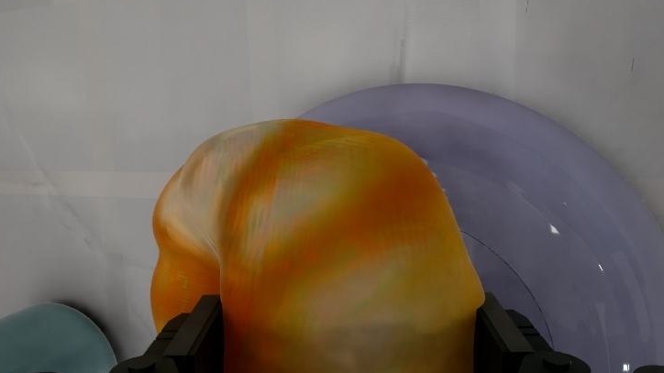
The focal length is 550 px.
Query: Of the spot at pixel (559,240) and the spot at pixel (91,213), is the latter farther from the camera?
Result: Yes.
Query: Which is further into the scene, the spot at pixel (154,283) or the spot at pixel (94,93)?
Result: The spot at pixel (94,93).
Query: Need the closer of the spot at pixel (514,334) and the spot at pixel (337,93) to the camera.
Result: The spot at pixel (514,334).
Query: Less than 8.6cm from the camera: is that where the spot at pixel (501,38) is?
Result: No.
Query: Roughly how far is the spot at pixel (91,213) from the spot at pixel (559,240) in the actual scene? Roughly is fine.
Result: About 22cm.
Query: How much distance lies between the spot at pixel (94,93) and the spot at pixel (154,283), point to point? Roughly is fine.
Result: About 13cm.
